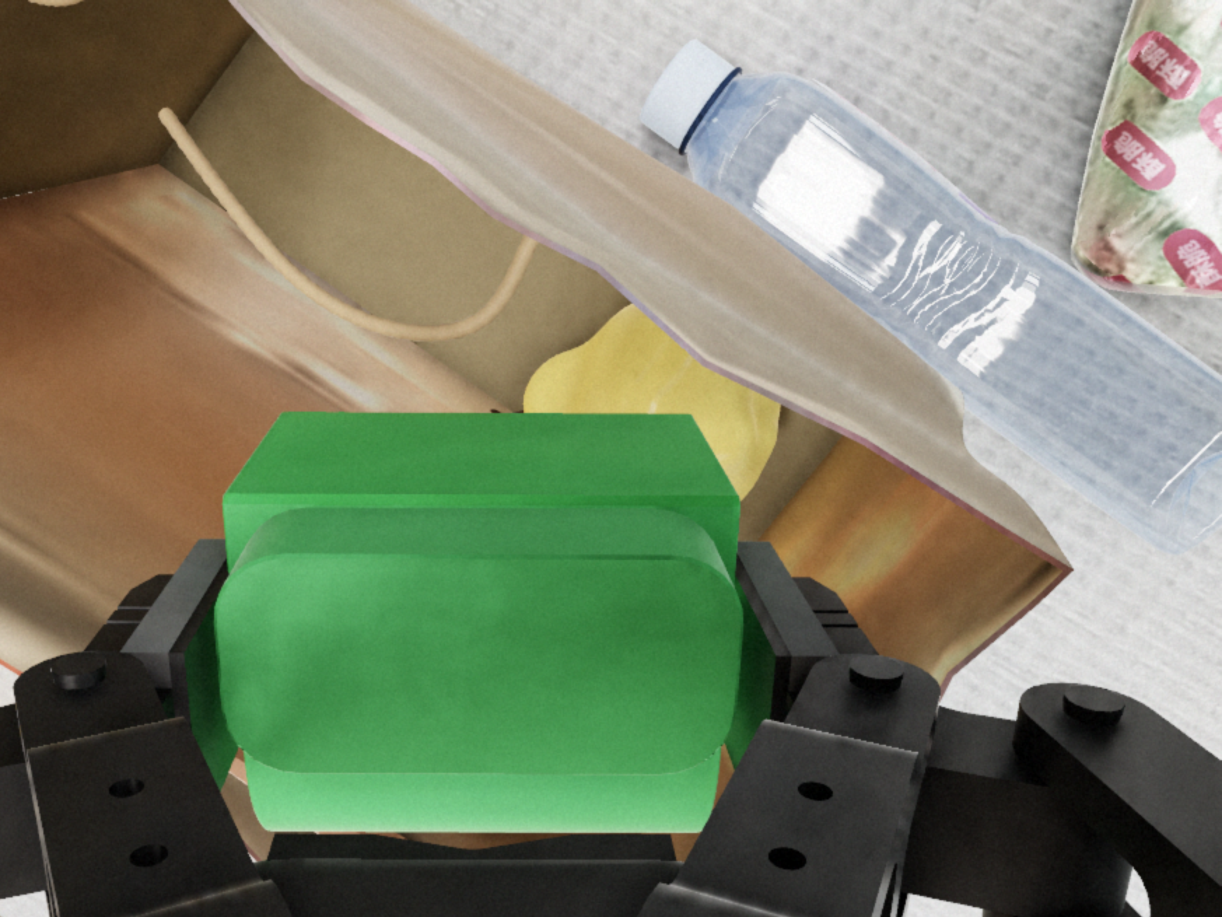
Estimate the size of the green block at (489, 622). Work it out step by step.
Actual size ≈ 5.7 cm
Edge pixels: (214, 621), (743, 623)
Size in pixels = √((743 − 214)² + (623 − 621)²) = 529 px
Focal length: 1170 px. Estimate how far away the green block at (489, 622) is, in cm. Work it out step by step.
Distance = focal length × actual size / size in pixels = 1170 × 5.7 / 529 = 12.6 cm
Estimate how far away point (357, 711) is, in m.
0.129
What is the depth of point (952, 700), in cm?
46.1
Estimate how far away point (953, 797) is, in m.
0.107
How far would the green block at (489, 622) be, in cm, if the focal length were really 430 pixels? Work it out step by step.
Distance = focal length × actual size / size in pixels = 430 × 5.7 / 529 = 4.6 cm
